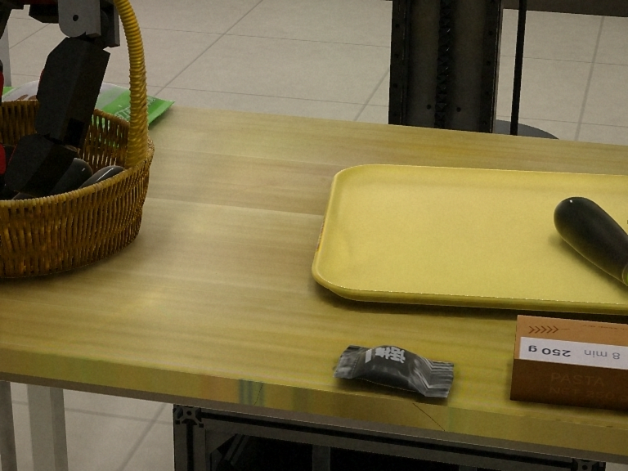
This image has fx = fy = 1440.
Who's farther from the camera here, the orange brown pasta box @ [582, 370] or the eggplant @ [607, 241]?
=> eggplant
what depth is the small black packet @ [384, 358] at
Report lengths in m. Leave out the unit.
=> 1.09
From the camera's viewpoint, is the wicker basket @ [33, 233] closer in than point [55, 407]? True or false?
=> True
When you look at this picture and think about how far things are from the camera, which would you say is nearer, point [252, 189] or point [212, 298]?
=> point [212, 298]
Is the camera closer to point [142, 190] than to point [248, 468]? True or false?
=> True
